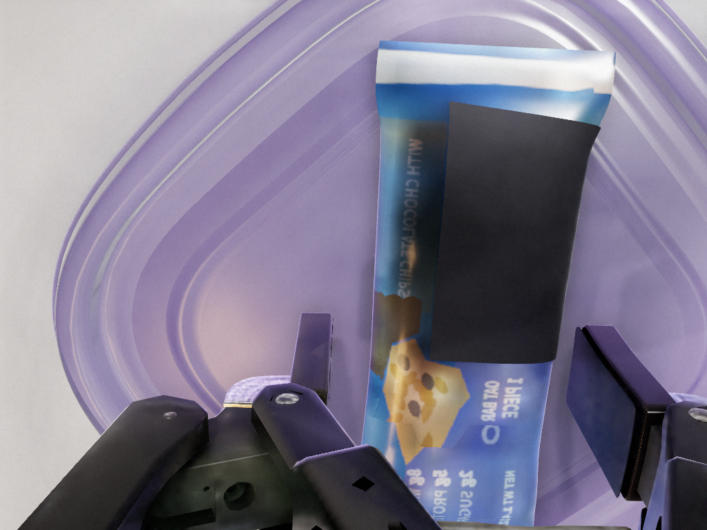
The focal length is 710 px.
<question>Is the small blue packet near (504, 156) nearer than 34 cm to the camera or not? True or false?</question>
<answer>true</answer>
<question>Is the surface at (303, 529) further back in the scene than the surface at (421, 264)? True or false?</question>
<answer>false</answer>
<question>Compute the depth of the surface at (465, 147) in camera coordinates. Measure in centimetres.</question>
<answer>roughly 14.8 cm</answer>
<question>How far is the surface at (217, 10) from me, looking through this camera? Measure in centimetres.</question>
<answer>roughly 15.3 cm</answer>
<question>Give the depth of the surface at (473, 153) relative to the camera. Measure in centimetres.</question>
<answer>roughly 14.8 cm</answer>
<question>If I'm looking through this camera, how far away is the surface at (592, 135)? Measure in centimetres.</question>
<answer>roughly 15.0 cm</answer>
